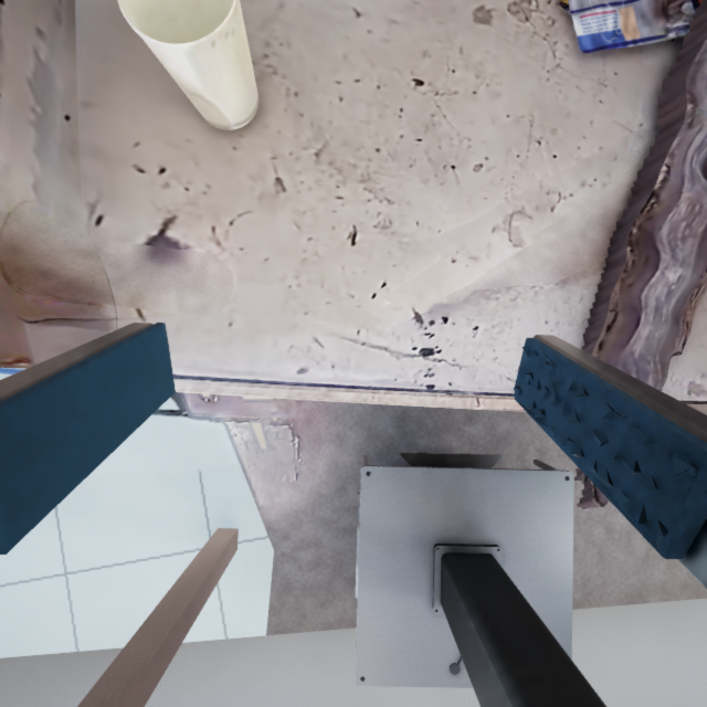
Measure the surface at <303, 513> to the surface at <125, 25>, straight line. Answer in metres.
About 1.232 m.

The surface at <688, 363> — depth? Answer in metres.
About 0.360 m.

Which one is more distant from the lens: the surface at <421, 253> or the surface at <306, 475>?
The surface at <306, 475>.

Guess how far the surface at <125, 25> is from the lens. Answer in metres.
About 0.358 m.

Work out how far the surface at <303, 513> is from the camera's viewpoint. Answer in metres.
About 1.220 m.

